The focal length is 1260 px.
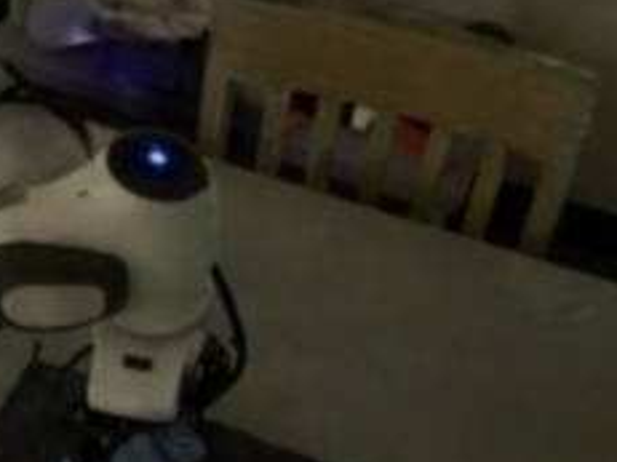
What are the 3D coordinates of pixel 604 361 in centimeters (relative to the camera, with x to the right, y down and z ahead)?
(27.8, 12.4, 127.0)

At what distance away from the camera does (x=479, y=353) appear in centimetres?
125.7

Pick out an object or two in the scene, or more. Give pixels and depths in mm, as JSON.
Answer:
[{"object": "chair", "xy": [324, 38], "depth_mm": 1392}]

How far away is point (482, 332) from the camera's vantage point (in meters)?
1.276

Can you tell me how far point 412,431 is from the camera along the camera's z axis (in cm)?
118.5

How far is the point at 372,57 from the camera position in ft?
4.570

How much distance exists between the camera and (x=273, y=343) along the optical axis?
1.234m

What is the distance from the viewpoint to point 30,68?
6.426ft

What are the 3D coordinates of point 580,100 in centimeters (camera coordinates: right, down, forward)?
(27.5, -13.6, 134.8)

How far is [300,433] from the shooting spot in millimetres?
1167

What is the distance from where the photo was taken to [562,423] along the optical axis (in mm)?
1214
